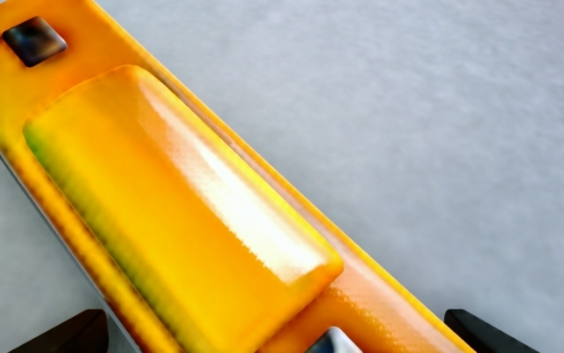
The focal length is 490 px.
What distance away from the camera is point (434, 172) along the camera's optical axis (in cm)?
17.1

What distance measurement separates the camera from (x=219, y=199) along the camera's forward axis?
0.309 ft

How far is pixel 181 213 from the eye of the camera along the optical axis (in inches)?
3.62

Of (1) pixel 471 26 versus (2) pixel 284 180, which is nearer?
(2) pixel 284 180

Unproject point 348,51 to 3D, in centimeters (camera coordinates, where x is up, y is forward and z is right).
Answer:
(5.2, 20.5, 2.8)

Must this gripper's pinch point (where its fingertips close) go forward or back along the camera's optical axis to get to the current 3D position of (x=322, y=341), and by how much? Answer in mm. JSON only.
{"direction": "back", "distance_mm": 37}

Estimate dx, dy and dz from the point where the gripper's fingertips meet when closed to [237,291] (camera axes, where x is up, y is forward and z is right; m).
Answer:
(0.017, -0.035, -0.006)

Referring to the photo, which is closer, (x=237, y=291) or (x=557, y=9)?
(x=237, y=291)

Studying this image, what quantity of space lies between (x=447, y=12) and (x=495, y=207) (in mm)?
100

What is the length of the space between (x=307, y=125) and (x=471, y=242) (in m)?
0.07

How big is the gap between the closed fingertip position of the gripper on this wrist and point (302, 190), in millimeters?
59

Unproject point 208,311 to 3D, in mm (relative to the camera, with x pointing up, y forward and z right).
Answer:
(-23, 83, -12)

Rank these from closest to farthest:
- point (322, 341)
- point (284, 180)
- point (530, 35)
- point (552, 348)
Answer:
point (322, 341), point (284, 180), point (552, 348), point (530, 35)

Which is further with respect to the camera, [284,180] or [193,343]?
[284,180]

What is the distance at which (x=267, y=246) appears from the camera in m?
0.09

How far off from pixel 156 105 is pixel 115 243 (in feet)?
0.11

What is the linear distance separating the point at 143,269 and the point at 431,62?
0.509ft

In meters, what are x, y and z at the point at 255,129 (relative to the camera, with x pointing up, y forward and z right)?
(0.017, 0.182, -0.010)

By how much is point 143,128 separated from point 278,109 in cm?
9.0

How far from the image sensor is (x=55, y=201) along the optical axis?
0.10 m

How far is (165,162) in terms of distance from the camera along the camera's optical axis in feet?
0.32

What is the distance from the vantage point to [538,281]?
0.487 ft

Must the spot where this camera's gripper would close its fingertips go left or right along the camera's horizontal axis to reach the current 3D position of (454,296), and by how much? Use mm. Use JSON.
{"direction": "right", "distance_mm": 53}

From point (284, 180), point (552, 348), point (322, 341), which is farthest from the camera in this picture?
point (552, 348)

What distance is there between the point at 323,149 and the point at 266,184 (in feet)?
0.26

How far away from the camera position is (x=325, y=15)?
21.8cm

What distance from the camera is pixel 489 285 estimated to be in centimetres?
14.8
